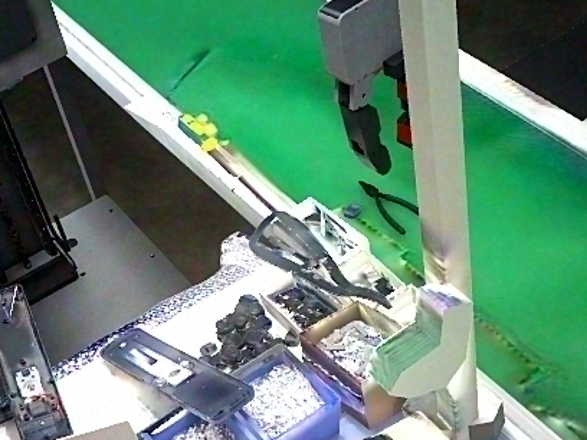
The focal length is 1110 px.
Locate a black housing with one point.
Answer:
(10, 319)

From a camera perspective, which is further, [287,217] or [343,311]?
[287,217]

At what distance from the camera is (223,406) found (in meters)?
1.44

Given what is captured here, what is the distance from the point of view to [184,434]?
4.937 feet

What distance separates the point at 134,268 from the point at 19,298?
644 mm

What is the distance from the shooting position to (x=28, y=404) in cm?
158.7

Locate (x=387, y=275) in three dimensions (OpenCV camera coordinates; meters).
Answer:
(0.142, 0.084, 1.693)

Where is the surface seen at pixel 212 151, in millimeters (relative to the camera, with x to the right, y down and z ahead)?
(-147, -123, 2013)

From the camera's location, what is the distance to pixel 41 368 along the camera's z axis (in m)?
1.62

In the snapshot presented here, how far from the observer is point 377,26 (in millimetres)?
1575

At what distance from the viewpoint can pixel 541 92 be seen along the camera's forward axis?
2.22 meters

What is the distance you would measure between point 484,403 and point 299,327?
1.056 ft

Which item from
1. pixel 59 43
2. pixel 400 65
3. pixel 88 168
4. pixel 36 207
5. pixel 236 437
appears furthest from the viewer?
pixel 88 168

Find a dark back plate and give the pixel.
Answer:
[151,360]

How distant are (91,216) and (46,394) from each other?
93.7cm

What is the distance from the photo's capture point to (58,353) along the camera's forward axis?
2.17 meters

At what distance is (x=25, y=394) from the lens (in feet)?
5.19

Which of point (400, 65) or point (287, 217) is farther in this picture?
point (287, 217)

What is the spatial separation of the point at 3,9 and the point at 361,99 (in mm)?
560
